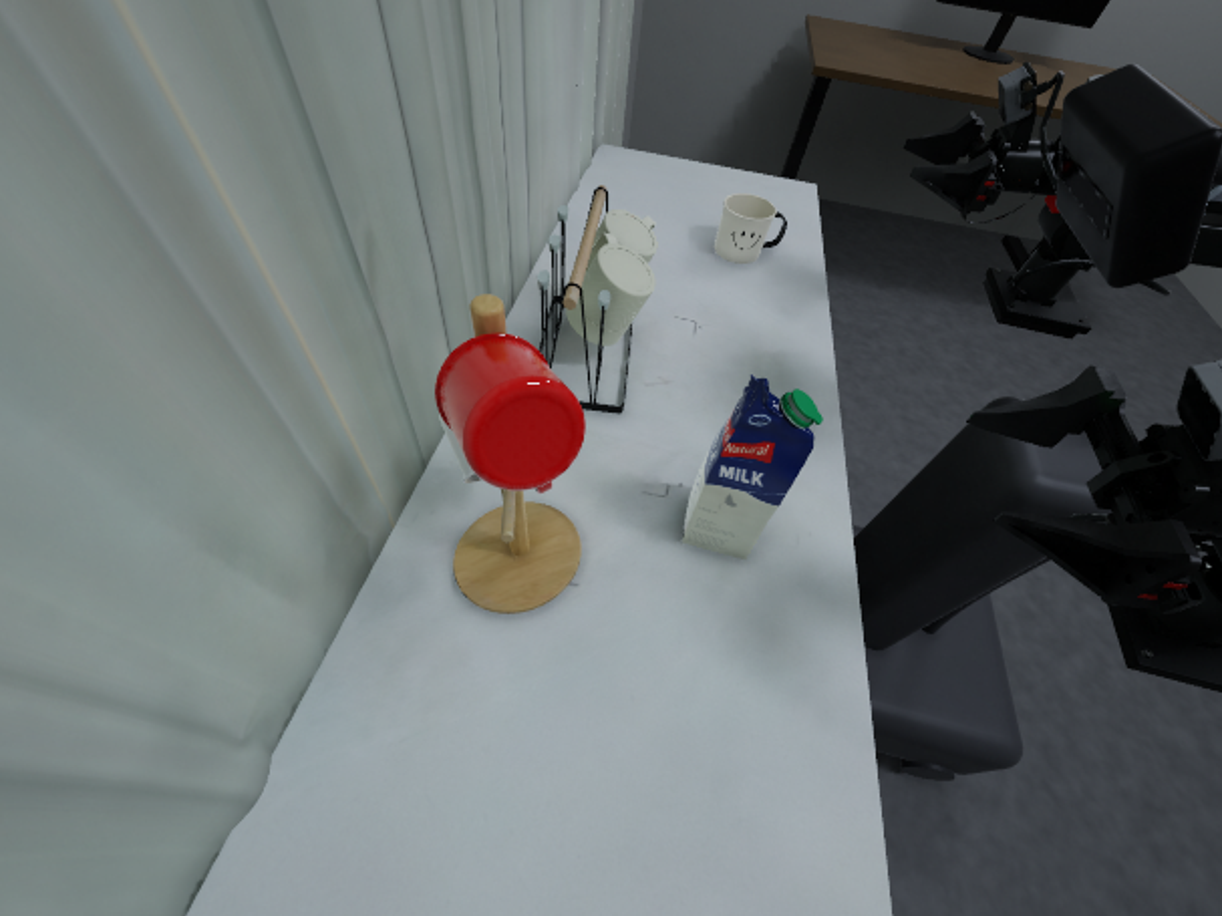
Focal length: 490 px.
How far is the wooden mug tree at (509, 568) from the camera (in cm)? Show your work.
Real size ~ 13.7 cm
Endpoints: (480, 607), (555, 507)
Apparent size = sqrt((555 - 480)**2 + (607 - 507)**2) = 125 px
Depth = focal length * real size / apparent size = 490 * 13.7 / 125 = 53.7 cm
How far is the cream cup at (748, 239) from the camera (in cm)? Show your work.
Real size ~ 12.2 cm
Endpoints: (744, 263), (758, 196)
Apparent size = sqrt((758 - 744)**2 + (263 - 196)**2) = 68 px
Depth = focal length * real size / apparent size = 490 * 12.2 / 68 = 87.9 cm
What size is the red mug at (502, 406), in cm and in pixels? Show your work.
Real size ~ 9.5 cm
Endpoints: (456, 348), (558, 476)
Apparent size = sqrt((558 - 456)**2 + (476 - 348)**2) = 164 px
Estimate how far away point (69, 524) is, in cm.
23.1
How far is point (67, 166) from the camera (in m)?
0.204
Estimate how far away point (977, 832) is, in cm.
107.0
